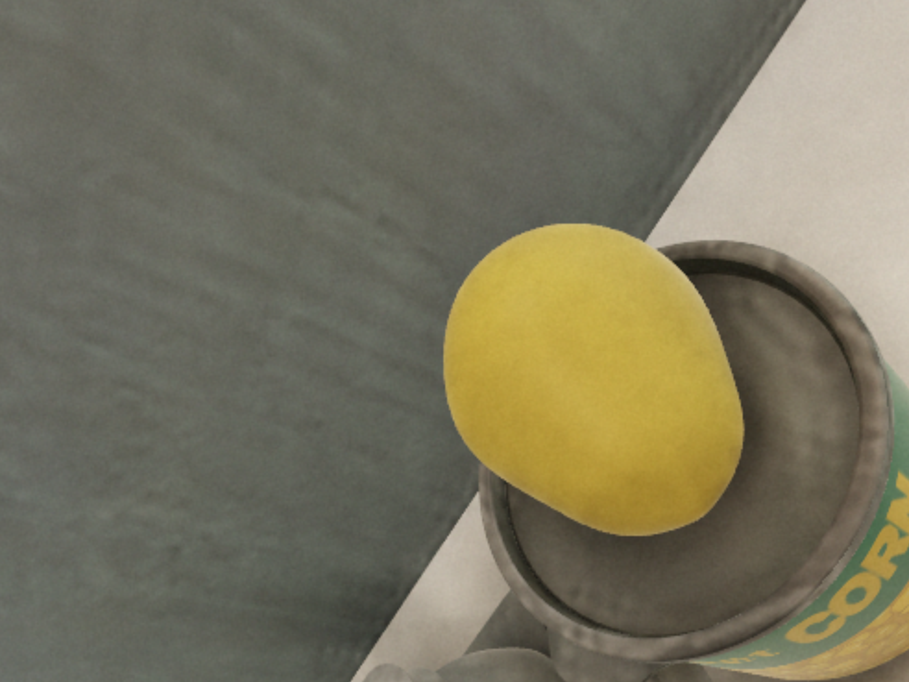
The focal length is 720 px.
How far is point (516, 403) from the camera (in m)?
0.083
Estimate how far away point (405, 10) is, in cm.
13.6
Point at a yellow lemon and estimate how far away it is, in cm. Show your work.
Pixel: (579, 390)
Edge pixels: (456, 294), (740, 456)
Apparent size = sqrt((740 - 456)^2 + (456 - 294)^2) = 327 px
True size: about 3.9 cm
Distance = focal length * true size / apparent size = 720 * 3.9 / 327 = 8.6 cm
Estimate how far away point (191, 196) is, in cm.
13.5
